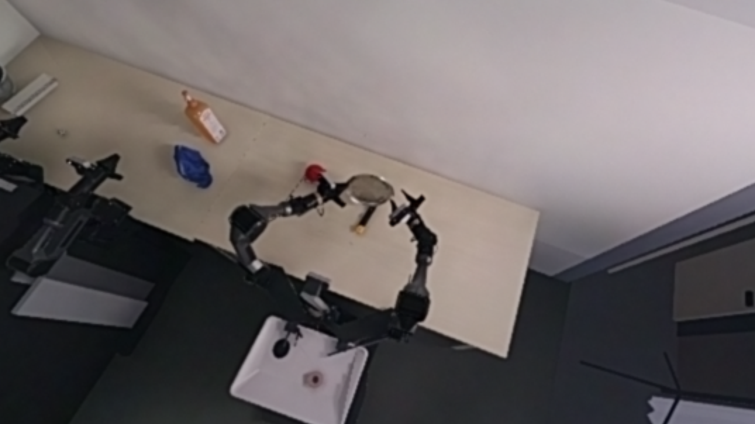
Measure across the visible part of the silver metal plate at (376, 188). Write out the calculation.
Physical size ≈ 19.7 cm
Edges: (345, 190), (391, 190)
Apparent size = 391 - 345 = 46 px
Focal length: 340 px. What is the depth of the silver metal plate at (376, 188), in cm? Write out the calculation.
Depth = focal length × physical size / apparent size = 340 × 19.7 / 46 = 145.6 cm
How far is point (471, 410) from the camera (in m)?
1.98
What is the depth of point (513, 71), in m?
1.01
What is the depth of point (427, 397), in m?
1.99
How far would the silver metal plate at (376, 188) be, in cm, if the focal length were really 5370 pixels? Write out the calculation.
Depth = focal length × physical size / apparent size = 5370 × 19.7 / 46 = 2299.8 cm
